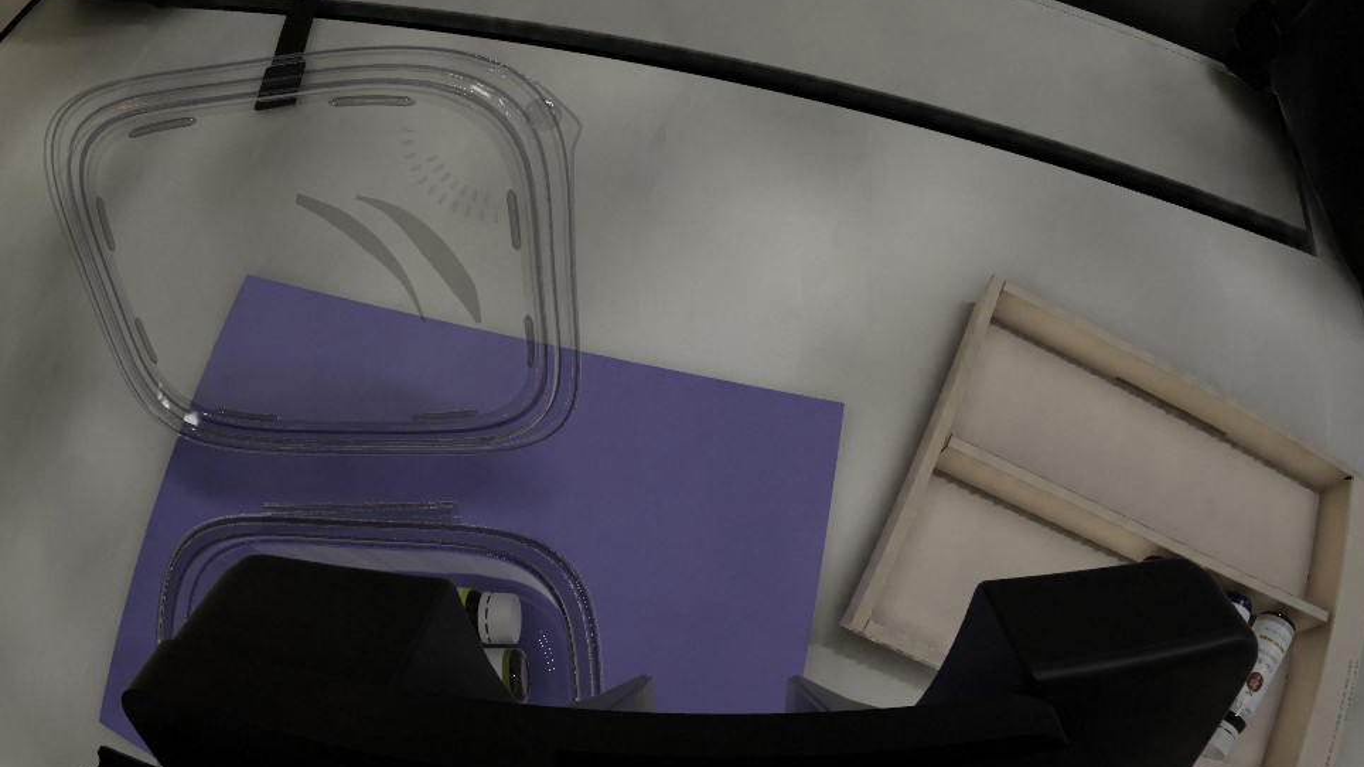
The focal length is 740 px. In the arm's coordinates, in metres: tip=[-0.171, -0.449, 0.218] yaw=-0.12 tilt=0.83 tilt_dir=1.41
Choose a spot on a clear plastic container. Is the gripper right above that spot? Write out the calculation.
Clear plastic container: at (282, 222)
Where the gripper would land: (704, 670)
Offset right in the picture ≈ -0.132 m
Offset up in the picture ≈ 0.119 m
Picture right, in the arm's axes = (cos(yaw), sin(yaw)) = (cos(-0.12), sin(-0.12)) = (0.993, -0.120)
Picture up, in the arm's axes = (-sin(yaw), cos(yaw)) = (0.120, 0.993)
Move = offset right · picture right + offset up · picture up = -0.132 · (0.993, -0.120) + 0.119 · (0.120, 0.993) = (-0.117, 0.134) m
New position = tip + move = (-0.171, -0.449) + (-0.117, 0.134) = (-0.288, -0.315) m
Length of the move = √((-0.117)² + 0.134²) = 0.178 m
Lined up (within 0.02 m)? 0.178 ≥ 0.02, so no
